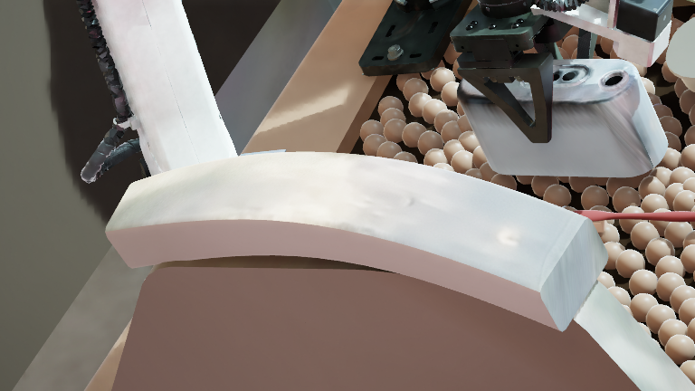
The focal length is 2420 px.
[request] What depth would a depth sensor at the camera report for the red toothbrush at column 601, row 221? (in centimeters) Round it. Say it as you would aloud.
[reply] one hundred sixty-eight centimetres
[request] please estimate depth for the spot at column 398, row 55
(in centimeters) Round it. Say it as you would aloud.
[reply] one hundred ninety-three centimetres
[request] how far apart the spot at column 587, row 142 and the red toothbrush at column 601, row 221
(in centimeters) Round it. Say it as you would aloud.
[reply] six centimetres
